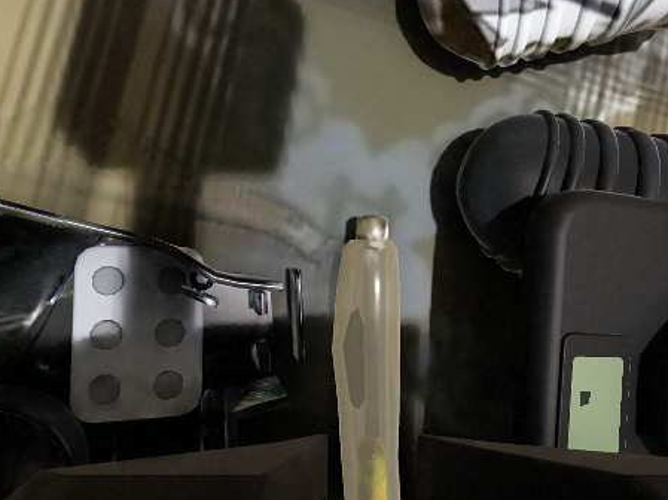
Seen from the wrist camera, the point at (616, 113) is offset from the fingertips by 7.1 cm to the right.
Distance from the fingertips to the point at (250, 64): 9.3 cm.
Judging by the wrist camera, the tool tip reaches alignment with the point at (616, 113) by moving up.
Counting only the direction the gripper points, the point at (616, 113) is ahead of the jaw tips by 3.1 cm.
